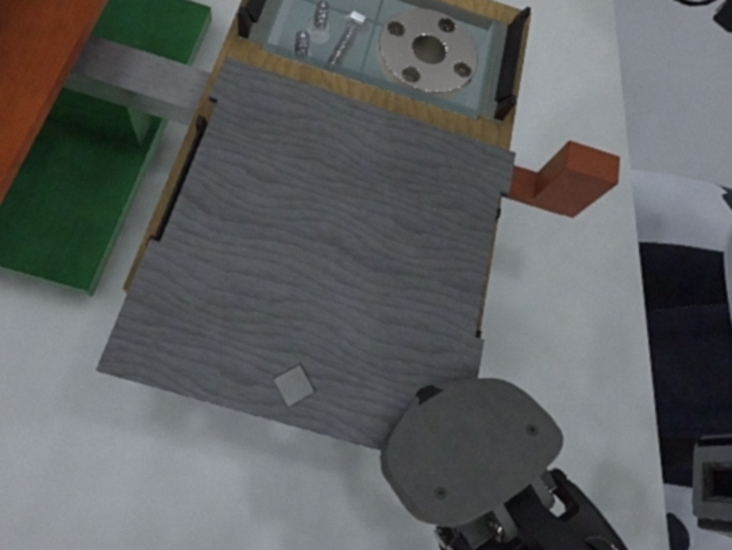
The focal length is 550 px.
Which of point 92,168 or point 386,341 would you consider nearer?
point 386,341

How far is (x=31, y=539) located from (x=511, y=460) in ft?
0.73

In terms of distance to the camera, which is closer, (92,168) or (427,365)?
(427,365)

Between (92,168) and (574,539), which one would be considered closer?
(574,539)

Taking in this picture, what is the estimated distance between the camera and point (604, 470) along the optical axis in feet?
1.04

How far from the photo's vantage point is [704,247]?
779mm

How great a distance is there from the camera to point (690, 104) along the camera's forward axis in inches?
55.70

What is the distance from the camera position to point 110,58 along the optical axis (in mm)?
265

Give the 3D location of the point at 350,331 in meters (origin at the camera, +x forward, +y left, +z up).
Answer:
(0.211, 0.006, -0.022)

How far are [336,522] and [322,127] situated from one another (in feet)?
0.64

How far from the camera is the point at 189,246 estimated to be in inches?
8.20

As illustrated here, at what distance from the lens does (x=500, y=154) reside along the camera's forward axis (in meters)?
0.25

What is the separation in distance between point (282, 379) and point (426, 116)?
156 millimetres

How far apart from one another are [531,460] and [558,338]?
0.551ft

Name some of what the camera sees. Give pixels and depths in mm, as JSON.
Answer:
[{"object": "small metal fastener", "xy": [316, 31], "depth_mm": 306}, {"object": "flat rectangular panel", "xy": [207, 312], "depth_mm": 202}, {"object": "small silver screw", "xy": [341, 50], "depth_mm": 304}]

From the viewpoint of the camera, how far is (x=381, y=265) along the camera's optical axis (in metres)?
0.22

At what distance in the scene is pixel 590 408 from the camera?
32.9 centimetres

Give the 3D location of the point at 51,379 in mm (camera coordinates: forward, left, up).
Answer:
(273, 160, -53)
